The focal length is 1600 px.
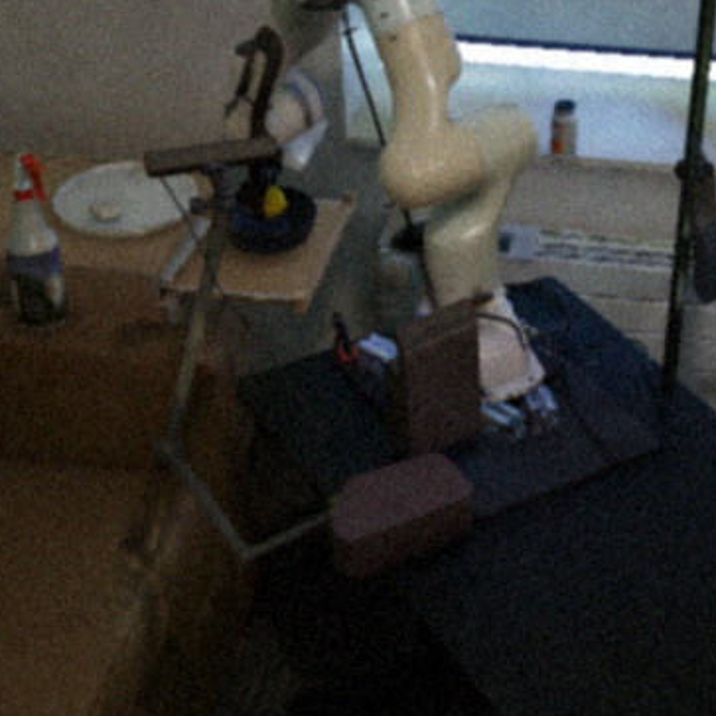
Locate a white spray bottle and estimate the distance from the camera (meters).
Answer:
[30,292], 2.705 meters

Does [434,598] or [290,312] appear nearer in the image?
[434,598]

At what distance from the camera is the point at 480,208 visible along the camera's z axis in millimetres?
2308

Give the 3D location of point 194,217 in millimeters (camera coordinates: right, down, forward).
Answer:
(-304, -260, 2993)

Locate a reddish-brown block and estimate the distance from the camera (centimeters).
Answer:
(434, 513), 211.7 centimeters

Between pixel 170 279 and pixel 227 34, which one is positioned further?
pixel 227 34

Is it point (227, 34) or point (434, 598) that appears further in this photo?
point (227, 34)

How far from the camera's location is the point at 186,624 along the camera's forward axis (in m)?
2.710

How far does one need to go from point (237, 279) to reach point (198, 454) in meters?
0.324

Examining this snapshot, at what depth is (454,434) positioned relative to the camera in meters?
2.238

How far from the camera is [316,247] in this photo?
294.2 cm

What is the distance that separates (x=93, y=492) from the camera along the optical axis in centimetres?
276.0

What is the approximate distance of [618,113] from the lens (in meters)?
3.159

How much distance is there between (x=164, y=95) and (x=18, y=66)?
30.4 cm

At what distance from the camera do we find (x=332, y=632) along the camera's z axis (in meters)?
3.117

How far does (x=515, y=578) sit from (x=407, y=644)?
98.1 cm

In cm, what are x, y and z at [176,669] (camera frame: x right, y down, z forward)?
(-29.5, 50.9, 263.7)

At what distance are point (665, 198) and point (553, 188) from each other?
21.8 cm

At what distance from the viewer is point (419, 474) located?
217.5 centimetres
